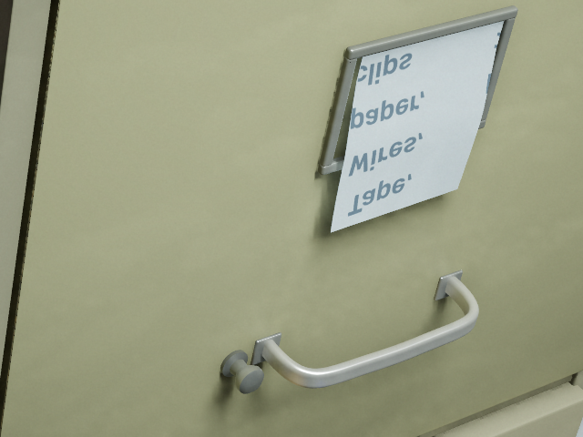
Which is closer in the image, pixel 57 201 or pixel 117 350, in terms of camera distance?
pixel 57 201

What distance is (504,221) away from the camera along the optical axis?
89.8 centimetres

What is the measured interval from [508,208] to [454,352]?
3.13 inches

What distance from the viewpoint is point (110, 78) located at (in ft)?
2.282

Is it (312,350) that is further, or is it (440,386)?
(440,386)

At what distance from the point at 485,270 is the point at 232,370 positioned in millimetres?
141

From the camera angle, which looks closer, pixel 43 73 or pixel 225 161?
pixel 43 73

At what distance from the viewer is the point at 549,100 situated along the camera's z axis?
2.837 ft

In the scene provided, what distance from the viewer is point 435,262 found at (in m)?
0.884

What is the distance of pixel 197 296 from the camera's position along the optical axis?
2.608ft

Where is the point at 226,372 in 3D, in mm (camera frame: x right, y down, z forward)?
(-26, 62, 832)

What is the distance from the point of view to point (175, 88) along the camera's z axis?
71.8cm

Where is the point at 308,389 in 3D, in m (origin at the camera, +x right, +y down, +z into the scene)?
(0.007, 0.072, 0.880)

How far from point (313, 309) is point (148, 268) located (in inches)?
4.09

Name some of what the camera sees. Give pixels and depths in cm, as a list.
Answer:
- paper label (408, 93): 79.6 cm

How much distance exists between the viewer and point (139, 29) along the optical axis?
27.18 inches

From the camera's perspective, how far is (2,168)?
692 millimetres
